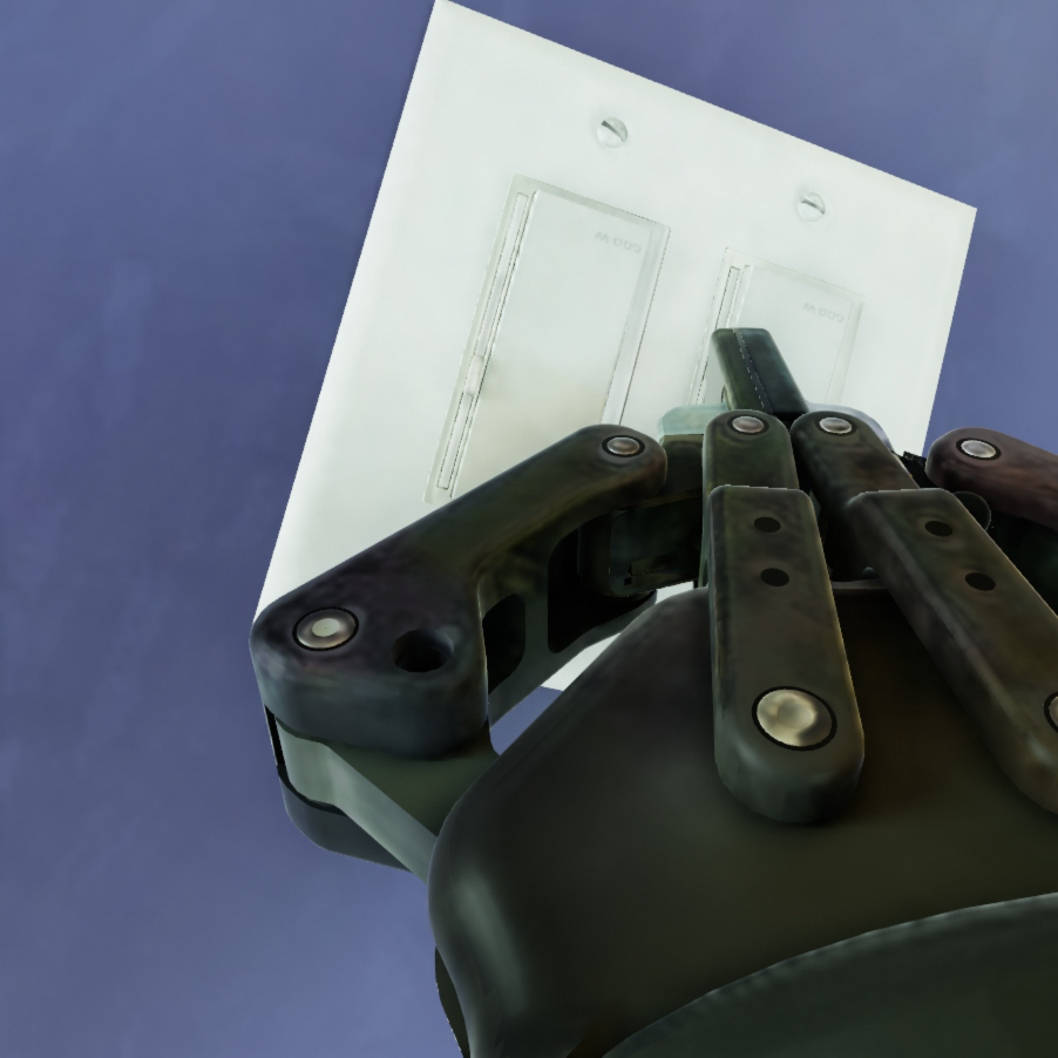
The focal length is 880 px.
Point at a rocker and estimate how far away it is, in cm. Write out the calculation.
Position in the image: (584, 333)
Edge pixels: (493, 343), (612, 375)
Size in the image = √((612 − 493)² + (375 − 343)²) = 123 px
True size ≈ 2.4 cm
Depth = focal length × true size ÷ size in the image = 880 × 2.4 ÷ 123 = 17.2 cm
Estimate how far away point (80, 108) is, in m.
0.157
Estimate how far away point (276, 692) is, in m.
0.084
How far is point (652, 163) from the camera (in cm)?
18.0
